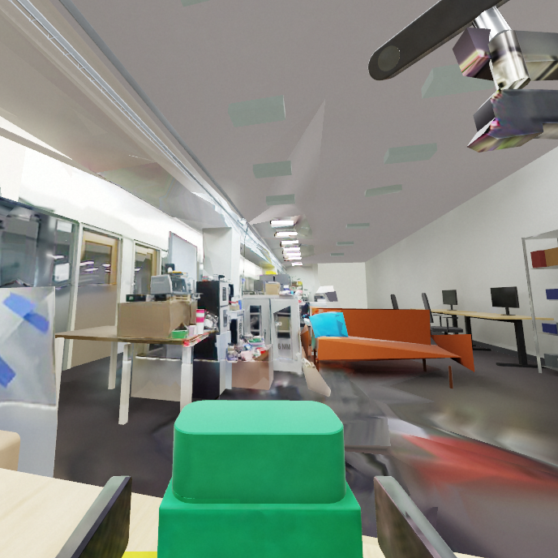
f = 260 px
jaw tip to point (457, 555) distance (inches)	11.7
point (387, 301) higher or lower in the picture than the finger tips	higher
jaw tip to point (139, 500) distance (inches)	11.9
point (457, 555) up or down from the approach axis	down
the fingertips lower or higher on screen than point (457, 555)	higher
